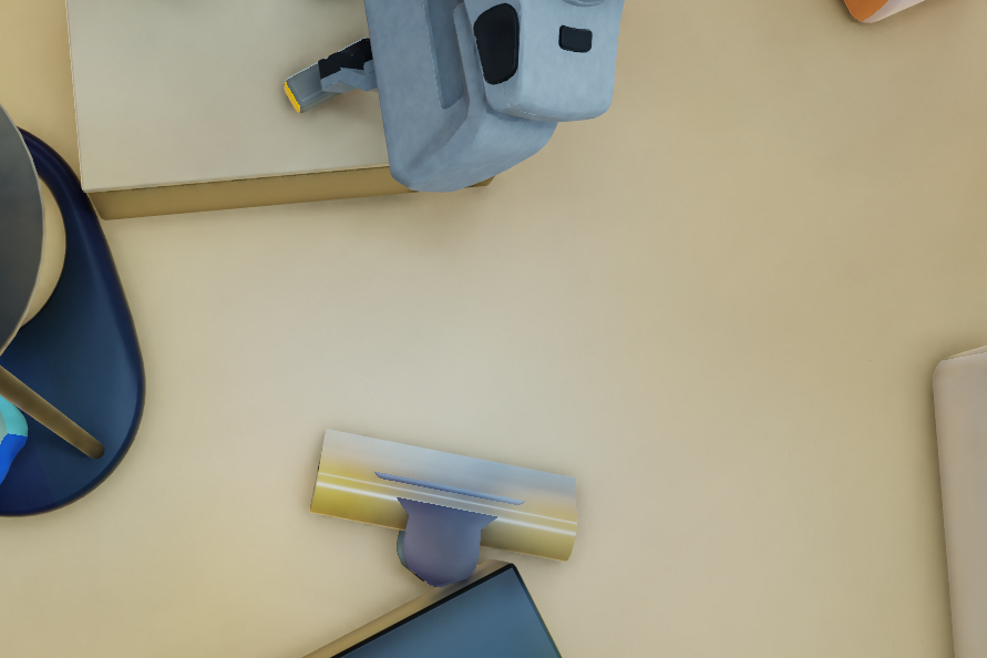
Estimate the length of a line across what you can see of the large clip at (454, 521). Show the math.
Real size ≈ 14.7 cm
Edges: (312, 494), (573, 545)
Size in pixels = √((573 − 312)² + (545 − 494)²) = 266 px
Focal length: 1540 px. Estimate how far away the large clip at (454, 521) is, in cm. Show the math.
Depth = focal length × real size / size in pixels = 1540 × 14.7 / 266 = 85.1 cm
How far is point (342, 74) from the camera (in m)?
0.742
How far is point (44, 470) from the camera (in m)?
0.844
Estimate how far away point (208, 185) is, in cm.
81.5
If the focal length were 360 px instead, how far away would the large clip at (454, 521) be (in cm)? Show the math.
Depth = focal length × real size / size in pixels = 360 × 14.7 / 266 = 19.9 cm
